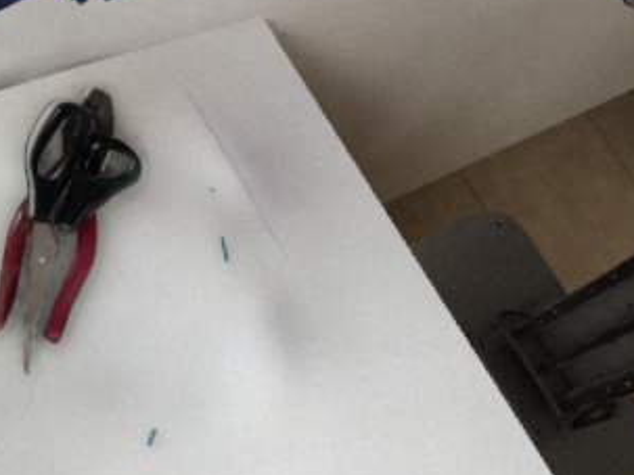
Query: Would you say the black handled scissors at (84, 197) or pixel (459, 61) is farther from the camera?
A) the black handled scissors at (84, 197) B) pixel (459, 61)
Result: B)
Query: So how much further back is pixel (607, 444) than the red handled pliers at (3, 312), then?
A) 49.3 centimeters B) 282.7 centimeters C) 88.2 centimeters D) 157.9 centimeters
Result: A)
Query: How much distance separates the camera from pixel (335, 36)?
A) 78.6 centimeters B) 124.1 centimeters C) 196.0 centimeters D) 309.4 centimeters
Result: A)
